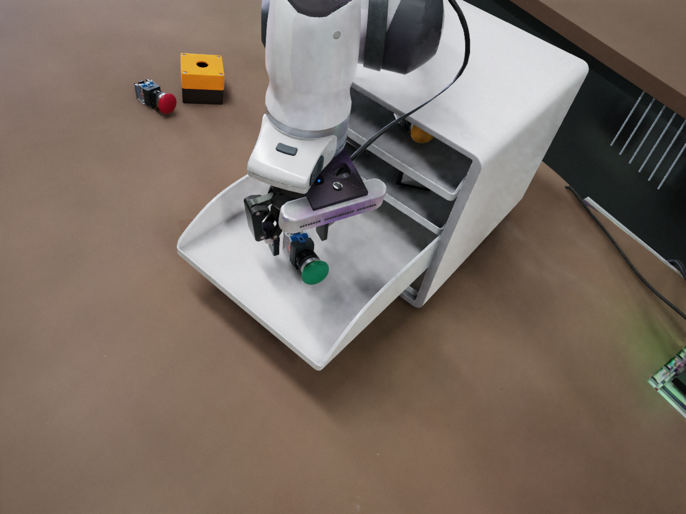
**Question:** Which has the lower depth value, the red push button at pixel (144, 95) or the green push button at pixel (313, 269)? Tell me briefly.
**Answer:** The green push button sits closer.

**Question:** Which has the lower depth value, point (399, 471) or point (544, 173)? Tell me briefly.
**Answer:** Point (399, 471) sits closer.

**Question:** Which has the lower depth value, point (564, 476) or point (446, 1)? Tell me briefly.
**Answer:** Point (564, 476) sits closer.

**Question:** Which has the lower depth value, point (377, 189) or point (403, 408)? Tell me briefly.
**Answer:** Point (377, 189) sits closer.

